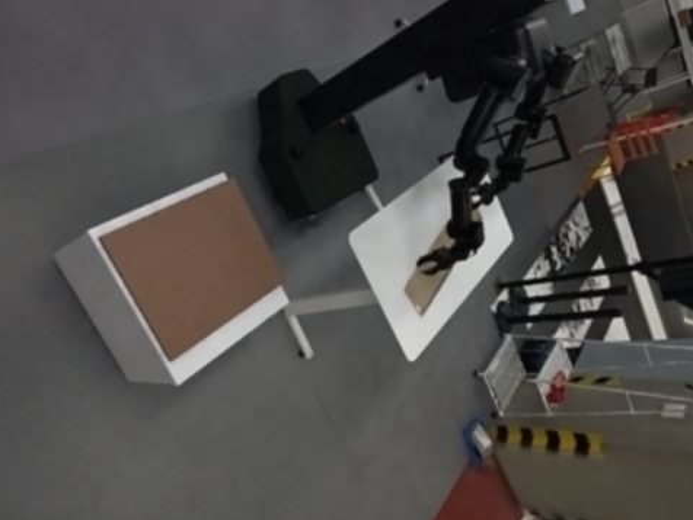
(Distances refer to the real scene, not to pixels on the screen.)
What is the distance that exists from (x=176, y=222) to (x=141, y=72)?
950mm

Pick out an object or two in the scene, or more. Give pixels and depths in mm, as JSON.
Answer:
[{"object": "rack", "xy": [545, 380], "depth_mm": 3395}, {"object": "brown board", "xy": [181, 303], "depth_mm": 1681}, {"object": "white box", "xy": [124, 343], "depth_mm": 1780}]

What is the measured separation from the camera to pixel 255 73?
270.9 centimetres

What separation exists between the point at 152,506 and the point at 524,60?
86.41 inches

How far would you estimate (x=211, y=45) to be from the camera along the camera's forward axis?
2.53m

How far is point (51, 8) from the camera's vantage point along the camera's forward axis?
198.6 centimetres

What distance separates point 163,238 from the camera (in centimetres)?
167.6

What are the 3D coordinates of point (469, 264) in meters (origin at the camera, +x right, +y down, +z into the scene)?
(0.605, 0.023, 2.445)

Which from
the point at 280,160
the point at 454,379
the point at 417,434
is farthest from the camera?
the point at 454,379

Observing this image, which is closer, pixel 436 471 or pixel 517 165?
pixel 517 165

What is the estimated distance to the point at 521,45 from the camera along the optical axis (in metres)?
1.70

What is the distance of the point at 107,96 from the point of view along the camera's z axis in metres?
2.09

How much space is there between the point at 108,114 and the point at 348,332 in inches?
66.67

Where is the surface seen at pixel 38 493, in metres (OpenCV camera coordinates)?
(-1.094, 0.828, 1.674)

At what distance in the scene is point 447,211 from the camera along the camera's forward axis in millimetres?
2390

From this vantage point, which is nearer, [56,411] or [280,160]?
[56,411]

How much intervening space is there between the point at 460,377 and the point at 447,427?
0.39 m

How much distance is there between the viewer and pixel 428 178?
232.7 cm
